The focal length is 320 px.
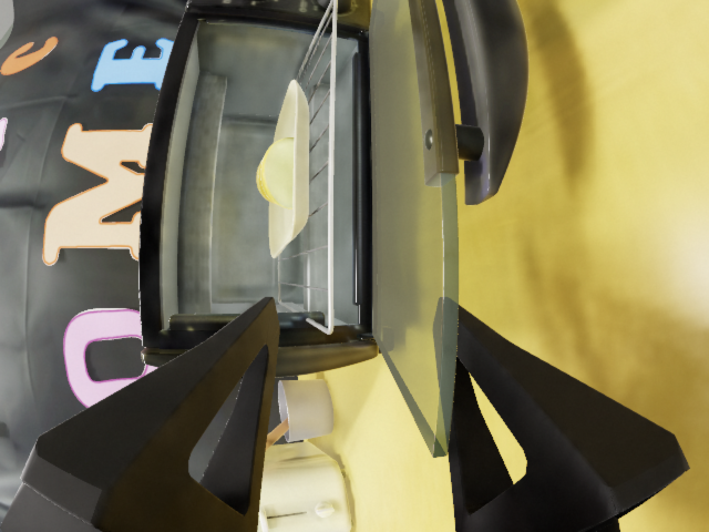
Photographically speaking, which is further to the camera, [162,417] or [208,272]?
[208,272]

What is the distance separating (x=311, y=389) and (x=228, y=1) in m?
0.490

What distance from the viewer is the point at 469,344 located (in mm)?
68

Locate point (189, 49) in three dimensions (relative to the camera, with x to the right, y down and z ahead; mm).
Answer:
(-137, -180, 195)

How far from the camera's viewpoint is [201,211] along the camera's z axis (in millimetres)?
286

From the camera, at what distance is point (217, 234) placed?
1.330 feet

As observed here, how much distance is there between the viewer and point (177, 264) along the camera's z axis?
0.906 feet

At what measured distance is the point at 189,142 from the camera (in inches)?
10.98

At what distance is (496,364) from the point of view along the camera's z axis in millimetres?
54

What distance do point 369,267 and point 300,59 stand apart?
23.2cm

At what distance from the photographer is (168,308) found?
23.5cm

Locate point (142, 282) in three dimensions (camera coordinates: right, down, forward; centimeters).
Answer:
(-14.8, 1.1, 18.7)

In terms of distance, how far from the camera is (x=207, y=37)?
224 millimetres

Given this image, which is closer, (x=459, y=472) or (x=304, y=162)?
(x=459, y=472)

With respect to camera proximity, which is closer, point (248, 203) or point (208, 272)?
point (208, 272)

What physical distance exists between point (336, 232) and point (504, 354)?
265 millimetres

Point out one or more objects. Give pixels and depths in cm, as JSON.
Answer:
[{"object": "white plate", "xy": [298, 115], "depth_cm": 19.9}, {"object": "silver wire rack", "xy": [330, 186], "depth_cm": 17.8}]

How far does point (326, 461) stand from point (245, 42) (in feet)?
1.730
